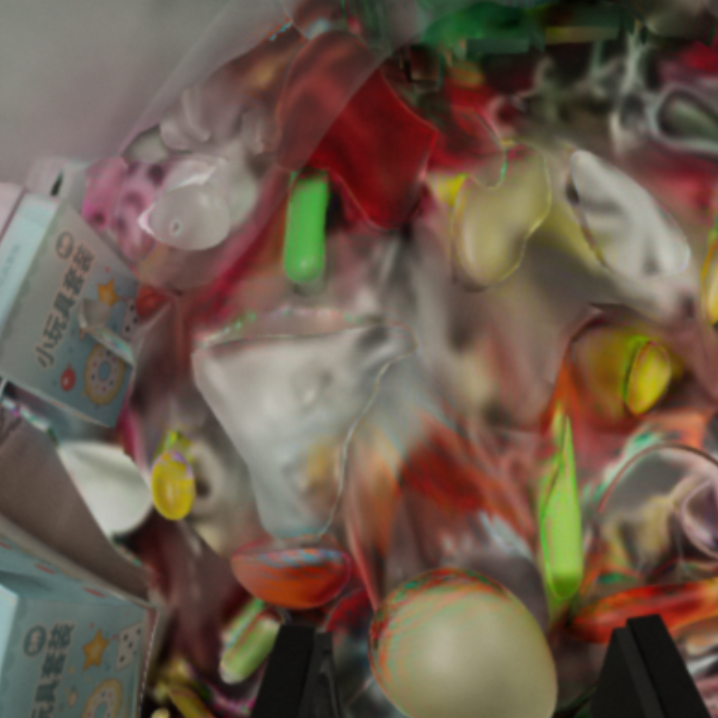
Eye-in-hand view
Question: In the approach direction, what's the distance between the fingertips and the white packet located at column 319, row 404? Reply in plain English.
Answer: 10.4 cm more.

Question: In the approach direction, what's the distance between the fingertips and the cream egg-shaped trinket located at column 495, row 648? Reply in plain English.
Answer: 1.8 cm more.

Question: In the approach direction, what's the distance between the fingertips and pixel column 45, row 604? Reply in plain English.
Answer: 2.2 cm more.

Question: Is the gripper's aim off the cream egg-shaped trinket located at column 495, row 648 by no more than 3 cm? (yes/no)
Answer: yes

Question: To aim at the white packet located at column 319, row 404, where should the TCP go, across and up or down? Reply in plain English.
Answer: It needs 4.5 cm to the left and 1.2 cm up.

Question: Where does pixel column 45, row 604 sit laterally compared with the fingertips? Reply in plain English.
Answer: 11.3 cm to the left, approximately.

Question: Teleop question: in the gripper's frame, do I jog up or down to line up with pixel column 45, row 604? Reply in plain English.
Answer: To aim directly at pixel column 45, row 604, the end effector must shift, in its own frame, down.

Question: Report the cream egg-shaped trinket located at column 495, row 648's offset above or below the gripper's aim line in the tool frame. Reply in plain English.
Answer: For the arm to point straight at the cream egg-shaped trinket located at column 495, row 648, its up/down shift in the tool frame is 1.1 cm down.

